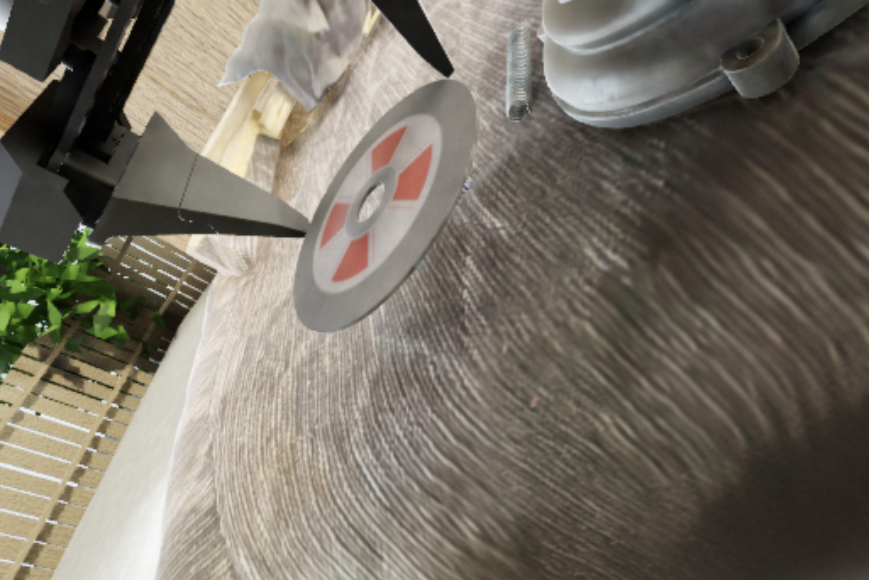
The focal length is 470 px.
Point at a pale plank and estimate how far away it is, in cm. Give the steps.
Pixel: (275, 112)
Edge pixels: (267, 128), (288, 90)
Size in pixels = √((288 - 267)² + (128 - 90)²) = 43 px
True size ≈ 5.7 cm
Distance = focal length × true size / size in pixels = 470 × 5.7 / 43 = 62.3 cm
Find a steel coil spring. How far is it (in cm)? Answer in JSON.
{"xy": [520, 61], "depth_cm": 23.9}
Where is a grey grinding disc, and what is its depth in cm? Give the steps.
Pixel: (373, 268)
Edge pixels: (306, 327), (466, 86)
Size in pixels = √((466 - 306)² + (327 - 86)²) = 289 px
True size ≈ 9.4 cm
Distance = focal length × true size / size in pixels = 470 × 9.4 / 289 = 15.3 cm
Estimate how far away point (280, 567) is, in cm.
21.9
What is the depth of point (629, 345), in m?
0.16
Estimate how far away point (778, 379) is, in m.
0.15
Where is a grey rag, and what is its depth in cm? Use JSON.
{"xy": [300, 34], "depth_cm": 54.0}
